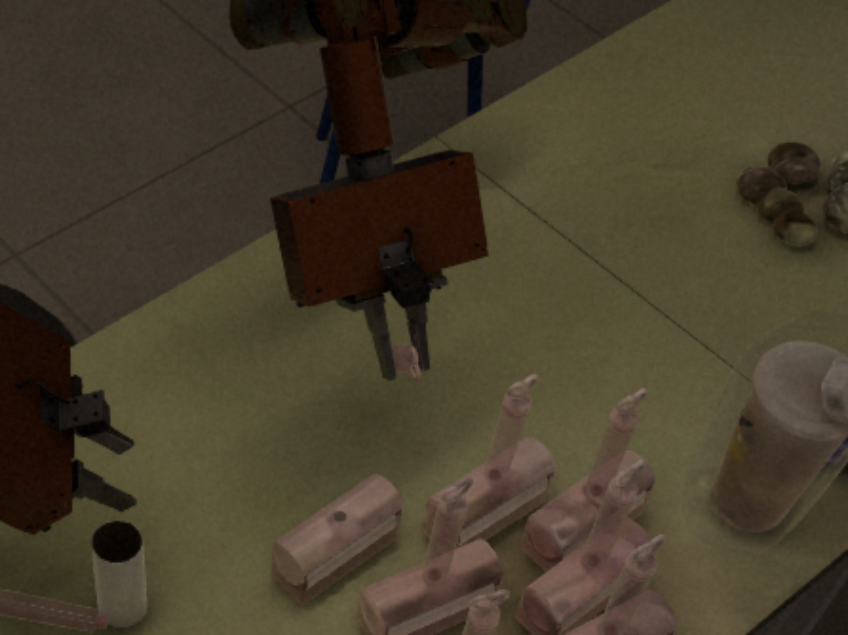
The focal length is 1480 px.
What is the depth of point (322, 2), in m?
1.089
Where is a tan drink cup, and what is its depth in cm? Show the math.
Pixel: (763, 445)
Edges: (718, 397), (842, 467)
Size in pixels = √((842 - 718)² + (467 - 397)²) = 142 px
Actual size ≈ 11.0 cm
Distance = focal length × actual size / size in pixels = 1480 × 11.0 / 142 = 114.6 cm
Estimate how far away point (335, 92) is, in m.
1.114
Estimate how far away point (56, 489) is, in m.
1.052
